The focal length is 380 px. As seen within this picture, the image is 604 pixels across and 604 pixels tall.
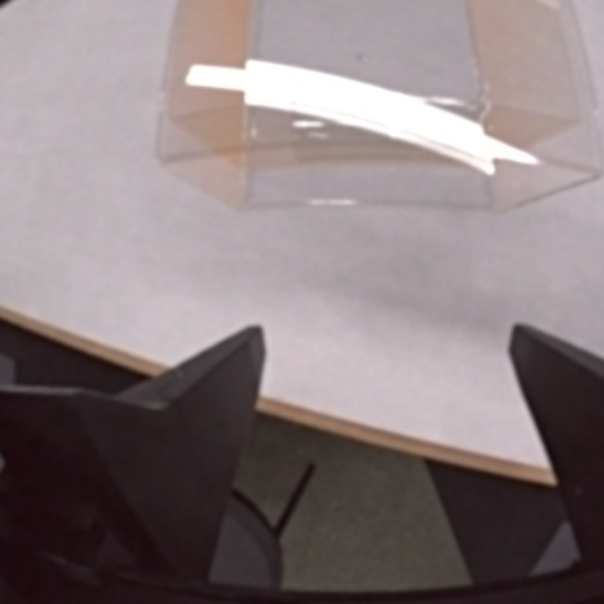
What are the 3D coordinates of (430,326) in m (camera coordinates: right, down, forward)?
(0.077, 0.014, 0.219)

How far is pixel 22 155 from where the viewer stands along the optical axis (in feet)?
0.801

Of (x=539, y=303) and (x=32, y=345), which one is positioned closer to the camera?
(x=539, y=303)

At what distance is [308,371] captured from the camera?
0.229 meters

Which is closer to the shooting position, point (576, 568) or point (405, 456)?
point (576, 568)

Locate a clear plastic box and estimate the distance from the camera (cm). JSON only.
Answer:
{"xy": [323, 87], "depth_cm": 11.0}

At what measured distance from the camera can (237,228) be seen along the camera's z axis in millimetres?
228

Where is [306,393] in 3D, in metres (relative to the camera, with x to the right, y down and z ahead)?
(0.003, 0.056, 0.230)

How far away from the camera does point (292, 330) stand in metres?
0.228

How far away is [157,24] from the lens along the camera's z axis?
22.5 cm

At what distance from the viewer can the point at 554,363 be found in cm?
7.7

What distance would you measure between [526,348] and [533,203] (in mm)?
161

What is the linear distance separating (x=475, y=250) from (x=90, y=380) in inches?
16.16

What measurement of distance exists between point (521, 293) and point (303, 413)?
0.165 m

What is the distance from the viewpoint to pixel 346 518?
0.950 metres

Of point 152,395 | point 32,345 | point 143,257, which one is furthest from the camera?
point 32,345

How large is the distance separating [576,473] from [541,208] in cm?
19.5

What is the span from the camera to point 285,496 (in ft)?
3.166
